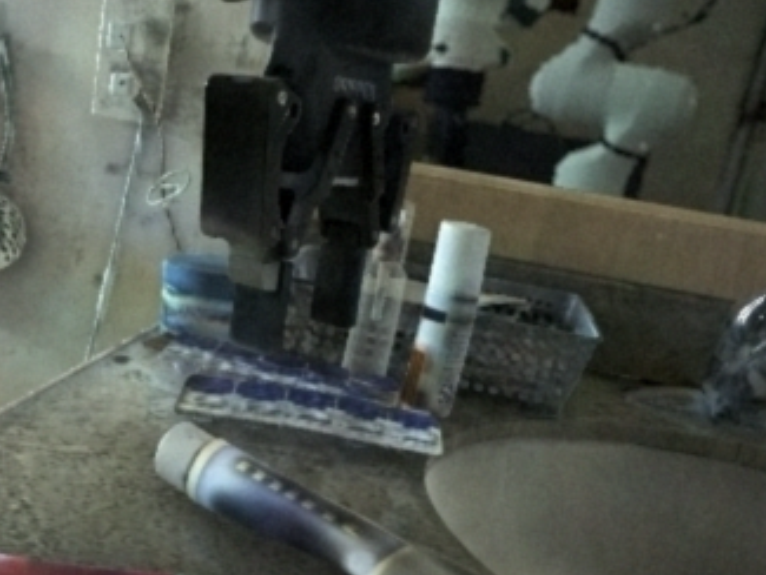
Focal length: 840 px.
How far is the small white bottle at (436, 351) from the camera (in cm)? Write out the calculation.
Physical size ≈ 3.3 cm
Endpoints: (412, 346), (463, 358)
Size in pixels = √((463 - 412)² + (358 - 346)²) = 52 px
Depth = focal length × physical size / size in pixels = 840 × 3.3 / 52 = 53.3 cm
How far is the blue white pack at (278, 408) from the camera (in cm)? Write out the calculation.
Physical size ≈ 14.7 cm
Endpoints: (181, 392), (440, 437)
Size in pixels = √((440 - 181)² + (437 - 392)²) = 263 px
Depth = focal length × physical size / size in pixels = 840 × 14.7 / 263 = 47.0 cm
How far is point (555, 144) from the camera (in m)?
0.695
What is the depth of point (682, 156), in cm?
67.1
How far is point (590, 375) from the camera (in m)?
0.696
